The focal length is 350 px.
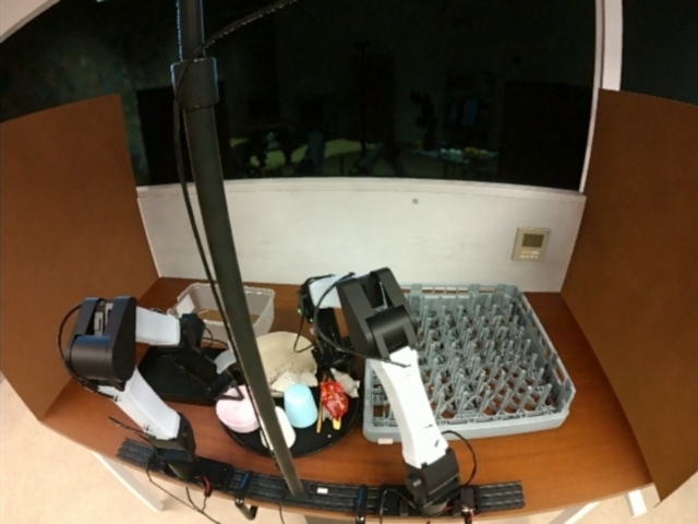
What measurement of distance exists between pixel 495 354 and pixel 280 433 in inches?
26.96

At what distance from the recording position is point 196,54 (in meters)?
0.190

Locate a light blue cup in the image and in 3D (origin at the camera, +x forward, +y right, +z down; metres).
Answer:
[295,400], at (0.700, -0.116, 0.297)

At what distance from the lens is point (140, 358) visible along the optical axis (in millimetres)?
909

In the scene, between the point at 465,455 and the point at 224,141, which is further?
the point at 224,141

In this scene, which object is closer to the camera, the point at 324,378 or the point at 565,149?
the point at 324,378

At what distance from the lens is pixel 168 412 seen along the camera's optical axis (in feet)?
1.716

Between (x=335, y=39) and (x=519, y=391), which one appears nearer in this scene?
(x=519, y=391)

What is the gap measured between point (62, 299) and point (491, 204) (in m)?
1.376

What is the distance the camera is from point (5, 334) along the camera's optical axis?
572 millimetres

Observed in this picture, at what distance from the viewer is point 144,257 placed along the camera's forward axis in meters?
1.220

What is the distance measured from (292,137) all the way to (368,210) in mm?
338

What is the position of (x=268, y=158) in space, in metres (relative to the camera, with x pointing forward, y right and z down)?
(1.093, -0.266, -0.342)

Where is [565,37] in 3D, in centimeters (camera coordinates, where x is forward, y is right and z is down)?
(76.9, 67.2, -69.6)

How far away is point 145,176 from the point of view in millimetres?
1166

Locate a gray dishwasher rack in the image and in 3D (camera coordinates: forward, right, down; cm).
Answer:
(501, 297), at (107.3, 50.6, 11.8)

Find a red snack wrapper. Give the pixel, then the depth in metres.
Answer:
(332, 399), 0.772 metres

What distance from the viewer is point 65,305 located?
2.657 feet

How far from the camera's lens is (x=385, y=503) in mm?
539

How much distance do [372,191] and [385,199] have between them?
0.048 meters
